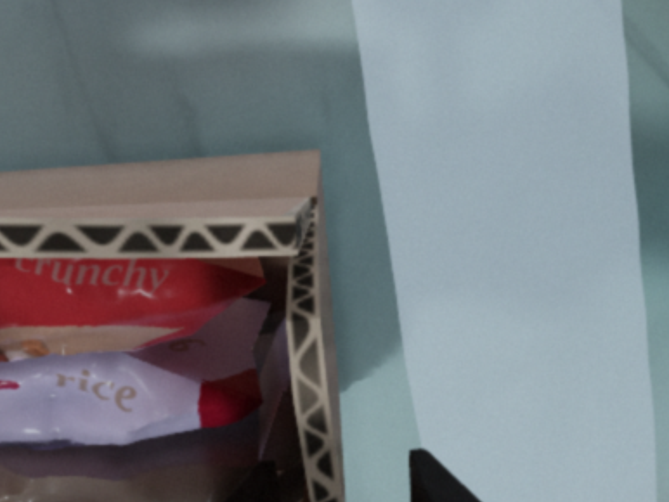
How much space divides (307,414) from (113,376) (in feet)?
0.385

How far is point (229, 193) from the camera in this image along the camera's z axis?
0.124m

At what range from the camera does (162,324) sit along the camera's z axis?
0.161 m

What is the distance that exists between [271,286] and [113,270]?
0.116m

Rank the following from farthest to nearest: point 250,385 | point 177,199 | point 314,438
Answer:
point 250,385 → point 177,199 → point 314,438

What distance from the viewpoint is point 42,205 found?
0.416ft

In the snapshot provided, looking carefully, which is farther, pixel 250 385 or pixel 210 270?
pixel 250 385

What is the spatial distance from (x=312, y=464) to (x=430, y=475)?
1.26 inches

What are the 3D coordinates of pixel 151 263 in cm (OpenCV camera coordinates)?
(-4.3, 0.3, 15.0)

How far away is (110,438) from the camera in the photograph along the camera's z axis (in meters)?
0.166

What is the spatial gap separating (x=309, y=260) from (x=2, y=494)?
121 mm

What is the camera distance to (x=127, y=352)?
172 mm

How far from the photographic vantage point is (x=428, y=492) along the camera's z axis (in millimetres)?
87

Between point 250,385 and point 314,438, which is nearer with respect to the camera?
point 314,438

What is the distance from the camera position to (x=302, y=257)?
79mm

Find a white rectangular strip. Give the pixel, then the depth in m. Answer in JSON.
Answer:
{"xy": [526, 324], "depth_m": 0.263}

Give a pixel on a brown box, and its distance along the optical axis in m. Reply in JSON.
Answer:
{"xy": [292, 227], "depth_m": 0.057}

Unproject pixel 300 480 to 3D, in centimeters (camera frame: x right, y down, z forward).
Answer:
(-0.9, 5.9, 16.1)

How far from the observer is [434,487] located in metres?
0.088
